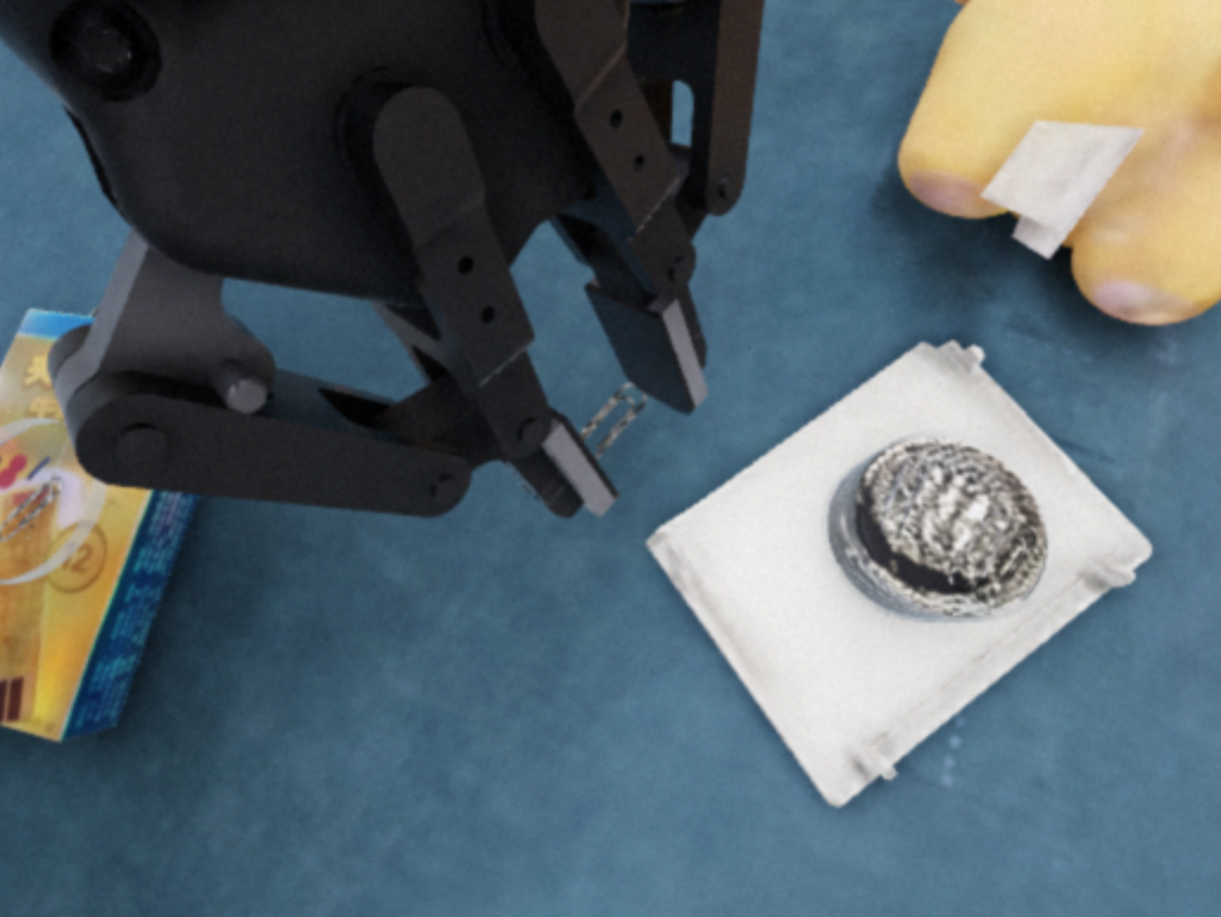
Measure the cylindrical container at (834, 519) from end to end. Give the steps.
True size ≈ 6.1 cm
Opposite edges: (940, 429), (940, 622)
Size in pixels = 622 - 429 = 193 px
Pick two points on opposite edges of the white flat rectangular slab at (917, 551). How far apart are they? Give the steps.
True size ≈ 14.2 cm
Opposite edges: (739, 679), (1060, 451)
Size in pixels = sqrt((1060 - 739)^2 + (679 - 451)^2) = 394 px
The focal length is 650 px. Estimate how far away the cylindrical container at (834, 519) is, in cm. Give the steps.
Depth = focal length * true size / size in pixels = 650 * 6.1 / 193 = 20.5 cm
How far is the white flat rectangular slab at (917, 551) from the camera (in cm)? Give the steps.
Depth = focal length * true size / size in pixels = 650 * 14.2 / 394 = 23.4 cm
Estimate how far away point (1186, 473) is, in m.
0.232
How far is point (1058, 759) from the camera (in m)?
0.207
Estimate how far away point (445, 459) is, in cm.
10.8
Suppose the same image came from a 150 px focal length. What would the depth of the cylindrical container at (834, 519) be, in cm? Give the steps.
Depth = focal length * true size / size in pixels = 150 * 6.1 / 193 = 4.7 cm
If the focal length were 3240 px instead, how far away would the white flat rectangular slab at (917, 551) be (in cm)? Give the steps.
Depth = focal length * true size / size in pixels = 3240 * 14.2 / 394 = 116.8 cm
